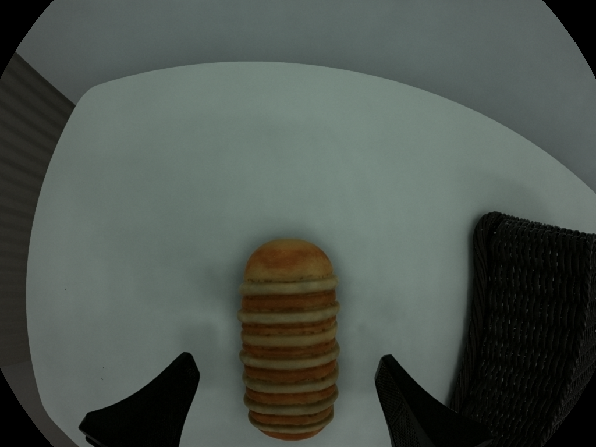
How far sideways must you move the gripper to be aligned with the long bread at pixel column 303, row 372? Give it in centimetres.

Right 1.0 cm

How far sideways must you move the gripper to be aligned with pixel column 385, row 67? Give it in centimetres.

Right 9.8 cm

How far sideways must you move the gripper to be aligned with pixel column 199, row 350? Give it in centimetres.

Left 7.0 cm

How far sideways must you move the gripper to be aligned with pixel column 188, row 61? Give it in centimetres.

Left 12.9 cm

Would the gripper still be short of pixel column 199, row 350 after advancing 6.1 cm in the direction it points? Answer yes or no.

No

How much up-down offset separates the long bread at pixel column 303, row 372 from the TCP's approach line in the tool frame? Give it in centimetres.

Down 1.0 cm

Looking down the gripper's axis, how far ahead of the tips is the long bread at pixel column 303, row 372? Give it in centimetres.

Around 0.7 cm

